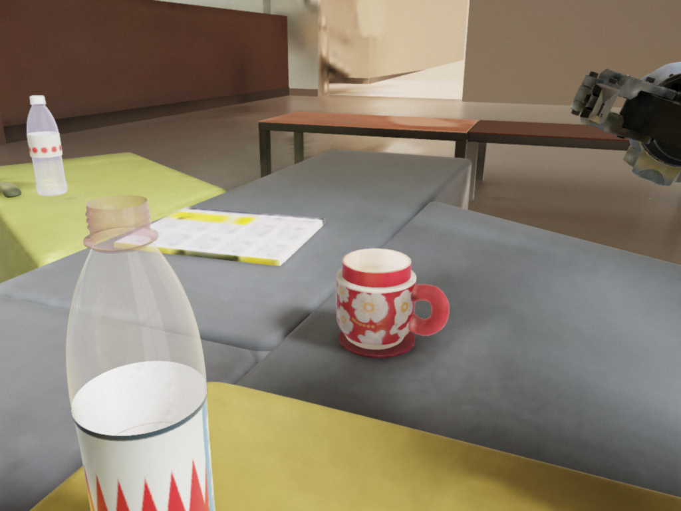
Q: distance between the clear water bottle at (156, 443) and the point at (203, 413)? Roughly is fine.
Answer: 3 cm
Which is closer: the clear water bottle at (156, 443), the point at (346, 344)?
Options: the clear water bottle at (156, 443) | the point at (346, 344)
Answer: the clear water bottle at (156, 443)
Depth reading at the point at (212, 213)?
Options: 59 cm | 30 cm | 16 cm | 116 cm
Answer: 116 cm
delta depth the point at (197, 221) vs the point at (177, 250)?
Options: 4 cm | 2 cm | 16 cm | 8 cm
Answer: 16 cm
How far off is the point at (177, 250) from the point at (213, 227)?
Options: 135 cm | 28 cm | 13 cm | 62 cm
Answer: 13 cm
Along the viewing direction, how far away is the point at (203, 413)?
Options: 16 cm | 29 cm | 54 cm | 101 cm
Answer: 29 cm
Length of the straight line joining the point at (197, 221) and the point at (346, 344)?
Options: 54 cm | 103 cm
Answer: 54 cm
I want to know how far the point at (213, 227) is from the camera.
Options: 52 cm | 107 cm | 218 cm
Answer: 107 cm
